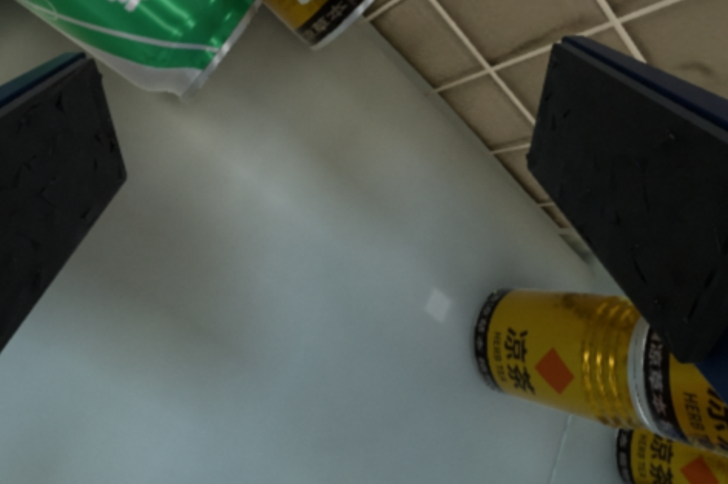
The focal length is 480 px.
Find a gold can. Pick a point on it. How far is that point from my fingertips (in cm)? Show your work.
Where the fingertips would meet: pixel (323, 114), depth ≈ 9.3 cm
Gold can: pixel (540, 327), depth ≈ 25.1 cm
Ahead = object depth - fingertip depth = 25.1 - 9.3 = 15.8 cm
Right of the fingertips ≈ 11.5 cm
Down from the fingertips ≈ 8.4 cm
Distance = √(ahead² + right² + down²) = √(15.8² + 11.5² + 8.4²) = 21.3 cm
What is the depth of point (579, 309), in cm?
24.3
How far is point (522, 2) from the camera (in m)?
0.230
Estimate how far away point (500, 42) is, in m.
0.255
